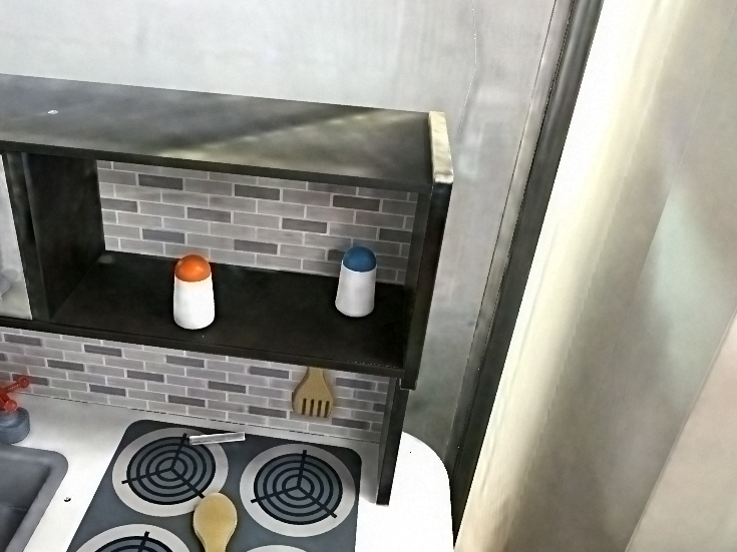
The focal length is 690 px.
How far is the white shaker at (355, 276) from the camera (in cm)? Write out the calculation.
Actual size ≈ 6.2 cm
Endpoints: (353, 316), (358, 246)
Size in pixels = √((358 - 353)² + (316 - 246)²) = 70 px
Depth = focal length × actual size / size in pixels = 690 × 6.2 / 70 = 61.1 cm
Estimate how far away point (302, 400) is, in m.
0.727
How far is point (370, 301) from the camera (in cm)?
59.4
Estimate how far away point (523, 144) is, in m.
0.806
